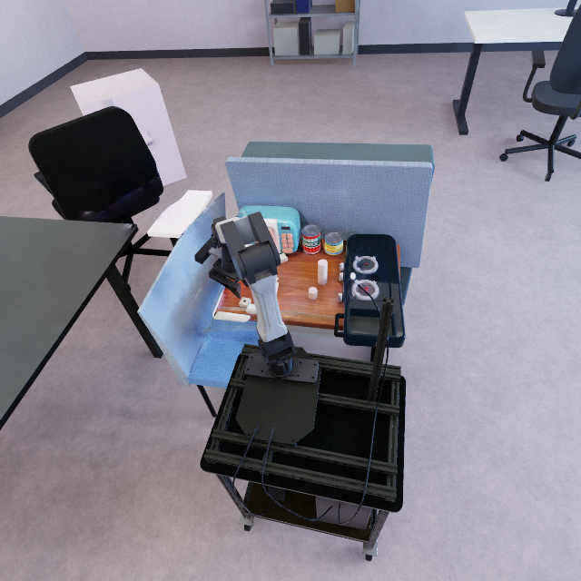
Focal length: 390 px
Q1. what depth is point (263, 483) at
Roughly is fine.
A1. 94 centimetres

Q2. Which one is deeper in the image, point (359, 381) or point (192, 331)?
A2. point (192, 331)

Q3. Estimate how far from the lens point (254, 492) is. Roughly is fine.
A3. 137 centimetres

